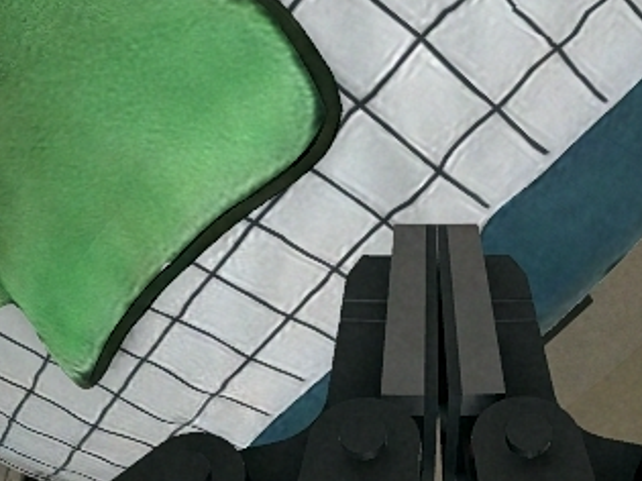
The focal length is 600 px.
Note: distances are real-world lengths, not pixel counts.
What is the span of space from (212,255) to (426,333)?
0.23 metres

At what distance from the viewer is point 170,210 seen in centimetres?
27.2

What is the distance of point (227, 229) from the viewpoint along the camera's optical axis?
0.28 meters

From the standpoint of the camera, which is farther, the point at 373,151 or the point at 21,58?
the point at 373,151

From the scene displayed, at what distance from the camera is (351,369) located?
0.08 m

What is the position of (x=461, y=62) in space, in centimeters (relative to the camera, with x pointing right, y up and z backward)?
(5.7, 7.4, -23.6)

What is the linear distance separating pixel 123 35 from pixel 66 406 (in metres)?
0.25

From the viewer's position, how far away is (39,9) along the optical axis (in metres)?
0.17

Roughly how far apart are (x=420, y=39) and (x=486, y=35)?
0.03 m

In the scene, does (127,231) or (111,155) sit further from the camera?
(127,231)

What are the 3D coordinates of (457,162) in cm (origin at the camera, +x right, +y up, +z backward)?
(6.1, 3.5, -26.5)

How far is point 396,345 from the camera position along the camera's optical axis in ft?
0.24

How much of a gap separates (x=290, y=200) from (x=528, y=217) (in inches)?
4.72

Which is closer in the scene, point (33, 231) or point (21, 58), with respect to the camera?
point (21, 58)

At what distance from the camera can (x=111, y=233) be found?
0.897 feet

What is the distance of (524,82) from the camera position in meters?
0.24

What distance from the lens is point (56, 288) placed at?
279mm

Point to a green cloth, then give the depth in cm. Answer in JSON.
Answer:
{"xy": [86, 155], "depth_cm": 24.0}
